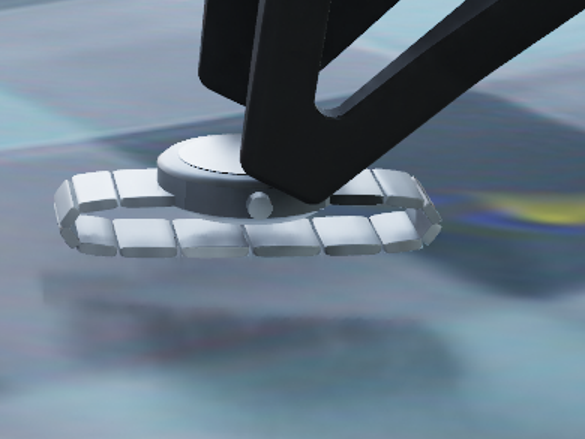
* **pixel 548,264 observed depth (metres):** 0.58
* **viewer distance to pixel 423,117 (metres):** 0.51
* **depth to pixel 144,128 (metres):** 0.65
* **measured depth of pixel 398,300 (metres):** 0.56
